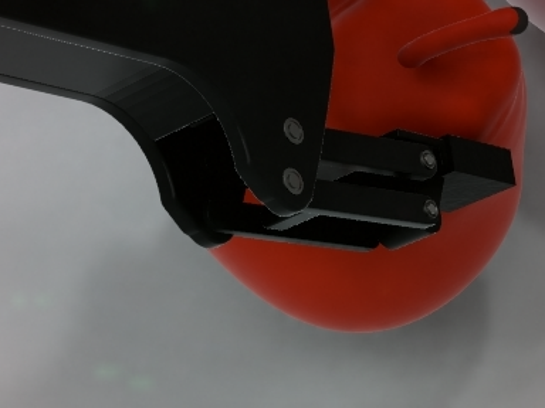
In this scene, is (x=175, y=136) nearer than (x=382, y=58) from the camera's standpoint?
Yes

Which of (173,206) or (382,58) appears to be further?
(382,58)

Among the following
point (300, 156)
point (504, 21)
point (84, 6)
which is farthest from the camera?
point (504, 21)

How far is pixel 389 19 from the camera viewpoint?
1.683 ft

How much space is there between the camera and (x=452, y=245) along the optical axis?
1.769 feet

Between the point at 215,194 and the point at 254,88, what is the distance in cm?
2.4

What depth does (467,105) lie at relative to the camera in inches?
19.95

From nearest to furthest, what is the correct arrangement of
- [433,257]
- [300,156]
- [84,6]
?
[84,6]
[300,156]
[433,257]

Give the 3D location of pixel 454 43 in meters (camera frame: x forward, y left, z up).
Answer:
(0.496, -0.036, 0.032)

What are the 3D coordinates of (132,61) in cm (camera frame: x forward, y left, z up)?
(44.0, 2.4, 2.5)

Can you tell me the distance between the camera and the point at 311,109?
0.463 meters

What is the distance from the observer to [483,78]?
0.507m

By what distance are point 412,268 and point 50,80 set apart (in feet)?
0.397

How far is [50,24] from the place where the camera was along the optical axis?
16.56 inches

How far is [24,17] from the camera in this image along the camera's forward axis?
0.417 meters

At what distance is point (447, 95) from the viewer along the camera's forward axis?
50.7cm

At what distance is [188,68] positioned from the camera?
17.46 inches

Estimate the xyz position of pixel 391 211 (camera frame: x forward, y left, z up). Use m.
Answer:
(0.476, -0.022, -0.001)

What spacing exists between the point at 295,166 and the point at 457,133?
0.063 metres

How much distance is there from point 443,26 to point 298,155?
0.067 metres

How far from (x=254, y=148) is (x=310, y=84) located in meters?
0.023

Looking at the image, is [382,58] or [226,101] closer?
[226,101]
